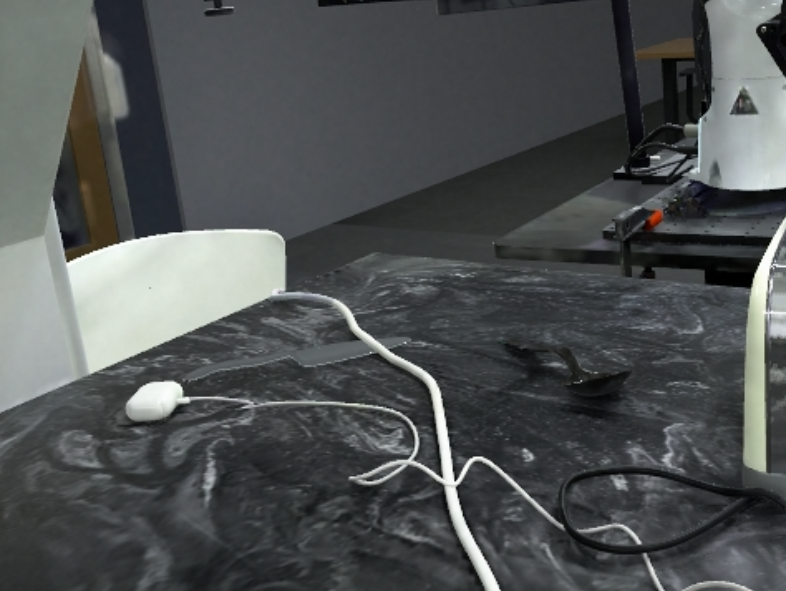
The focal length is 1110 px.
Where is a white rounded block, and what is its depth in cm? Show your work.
Location: (161, 395)
Opposite edges: (129, 417), (179, 385)
Size in pixels = √((179 - 129)² + (417 - 385)²) = 59 px
Physical size ≈ 5.7 cm
Depth = focal length · physical size / size in pixels = 1110 · 5.7 / 59 = 107.2 cm
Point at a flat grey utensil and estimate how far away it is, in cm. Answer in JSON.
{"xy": [352, 352], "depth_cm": 116.3}
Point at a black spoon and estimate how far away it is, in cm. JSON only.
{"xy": [581, 387], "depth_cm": 97.3}
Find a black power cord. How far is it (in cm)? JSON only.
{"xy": [720, 517], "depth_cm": 75.0}
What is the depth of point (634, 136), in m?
1.821
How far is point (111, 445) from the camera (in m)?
0.998
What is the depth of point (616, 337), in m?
1.138
